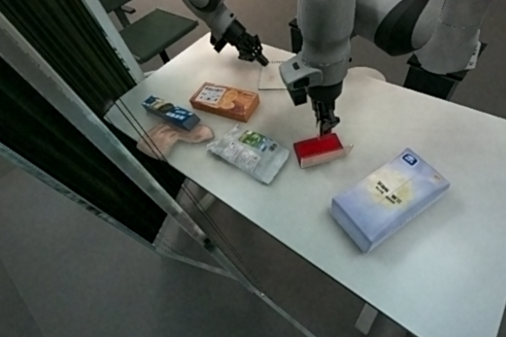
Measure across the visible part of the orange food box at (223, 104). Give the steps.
True span ≈ 10.1 cm
Edge pixels: (220, 116), (228, 87)
Span in the image = sqrt((228 - 220)^2 + (116 - 87)^2) = 30 px
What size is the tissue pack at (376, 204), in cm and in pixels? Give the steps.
True span ≈ 22.5 cm
Edge pixels: (344, 229), (429, 164)
Span in the image = sqrt((429 - 344)^2 + (229 - 164)^2) = 107 px
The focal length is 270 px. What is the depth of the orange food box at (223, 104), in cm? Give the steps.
Distance = focal length * true span / span in the image = 270 * 10.1 / 30 = 90.9 cm
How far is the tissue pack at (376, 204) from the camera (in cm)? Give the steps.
Distance = focal length * true span / span in the image = 270 * 22.5 / 107 = 56.8 cm
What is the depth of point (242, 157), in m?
0.720
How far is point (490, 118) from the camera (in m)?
0.719
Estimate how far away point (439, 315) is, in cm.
48.7
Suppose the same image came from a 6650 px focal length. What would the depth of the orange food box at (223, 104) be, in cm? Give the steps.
Distance = focal length * true span / span in the image = 6650 * 10.1 / 30 = 2238.8 cm
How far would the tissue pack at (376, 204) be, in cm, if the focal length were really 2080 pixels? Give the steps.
Distance = focal length * true span / span in the image = 2080 * 22.5 / 107 = 437.4 cm
